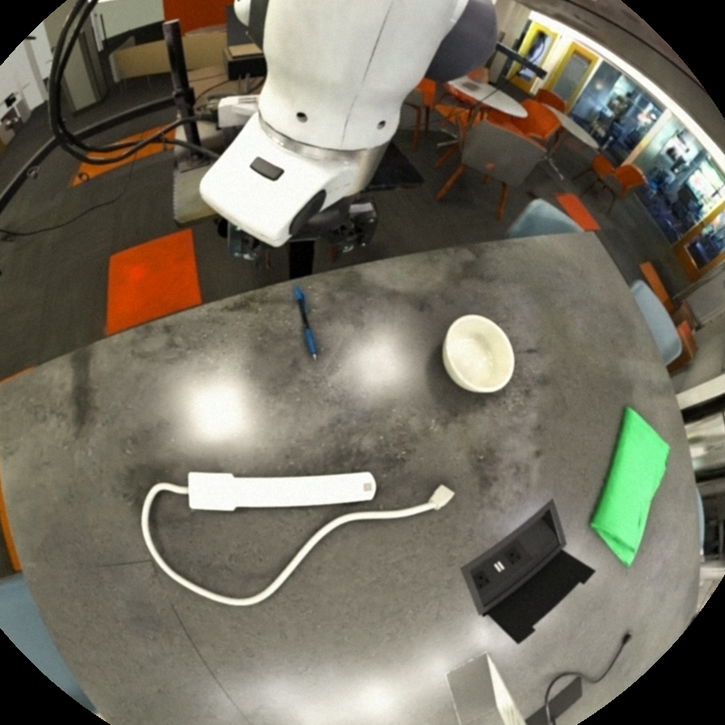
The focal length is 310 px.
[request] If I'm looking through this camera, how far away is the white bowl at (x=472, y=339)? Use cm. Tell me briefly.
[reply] Roughly 52.7 cm.
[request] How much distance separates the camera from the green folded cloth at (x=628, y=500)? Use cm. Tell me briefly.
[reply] It's about 47.0 cm away.
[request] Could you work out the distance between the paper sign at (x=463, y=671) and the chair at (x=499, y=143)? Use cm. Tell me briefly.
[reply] About 239.3 cm apart.
